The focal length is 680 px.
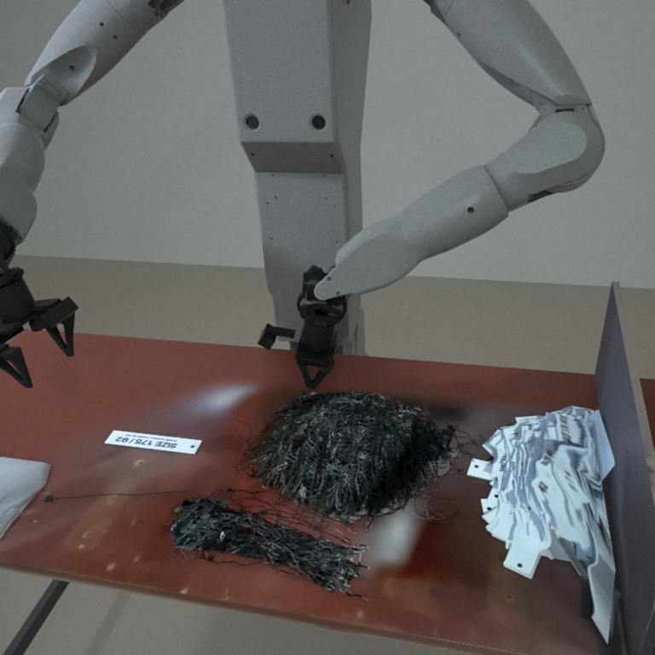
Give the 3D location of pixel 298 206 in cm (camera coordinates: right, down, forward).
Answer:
(-5.6, -23.5, 131.8)

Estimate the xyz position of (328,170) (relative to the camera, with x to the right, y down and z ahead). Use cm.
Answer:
(0.2, -29.2, 126.1)

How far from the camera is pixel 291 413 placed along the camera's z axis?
120.0cm

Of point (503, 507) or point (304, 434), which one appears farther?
point (304, 434)

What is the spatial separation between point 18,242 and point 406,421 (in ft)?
2.23

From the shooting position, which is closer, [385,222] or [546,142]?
[546,142]

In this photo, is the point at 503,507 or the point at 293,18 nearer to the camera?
the point at 503,507

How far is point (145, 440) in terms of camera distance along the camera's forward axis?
1.19 meters

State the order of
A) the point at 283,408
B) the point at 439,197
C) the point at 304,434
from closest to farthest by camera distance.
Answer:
the point at 439,197, the point at 304,434, the point at 283,408

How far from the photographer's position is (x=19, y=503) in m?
1.06

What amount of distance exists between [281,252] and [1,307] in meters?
0.56

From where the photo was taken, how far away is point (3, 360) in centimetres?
101.1

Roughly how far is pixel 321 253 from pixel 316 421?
1.233 ft

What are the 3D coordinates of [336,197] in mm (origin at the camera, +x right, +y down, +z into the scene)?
(17, -248, 1291)

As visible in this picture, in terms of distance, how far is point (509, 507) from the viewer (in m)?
1.00

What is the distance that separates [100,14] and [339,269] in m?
0.63

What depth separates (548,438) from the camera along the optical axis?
1064 mm

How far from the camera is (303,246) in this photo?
1.36m

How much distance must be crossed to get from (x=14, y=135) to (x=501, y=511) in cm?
99.6

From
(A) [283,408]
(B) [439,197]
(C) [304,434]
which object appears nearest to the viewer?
(B) [439,197]

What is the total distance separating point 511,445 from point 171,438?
57.8cm

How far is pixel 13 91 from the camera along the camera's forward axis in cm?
125.0

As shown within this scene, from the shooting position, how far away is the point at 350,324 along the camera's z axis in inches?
57.43
